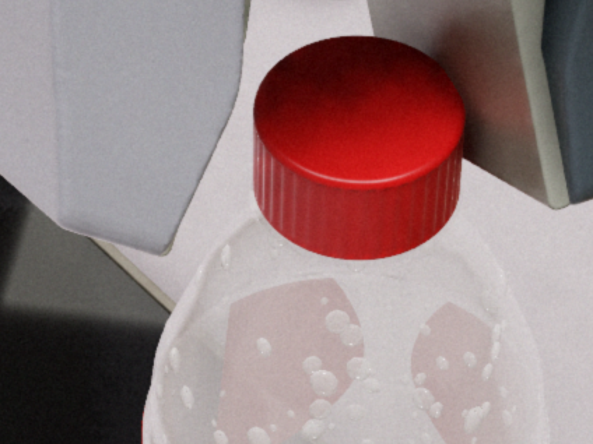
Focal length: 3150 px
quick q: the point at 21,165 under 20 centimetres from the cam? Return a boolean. False
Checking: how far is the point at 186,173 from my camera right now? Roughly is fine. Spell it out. Forty centimetres
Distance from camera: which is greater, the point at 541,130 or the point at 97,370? The point at 97,370
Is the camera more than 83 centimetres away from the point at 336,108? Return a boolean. False
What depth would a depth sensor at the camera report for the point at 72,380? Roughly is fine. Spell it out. Sixty-nine centimetres
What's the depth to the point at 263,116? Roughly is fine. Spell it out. Forty-four centimetres
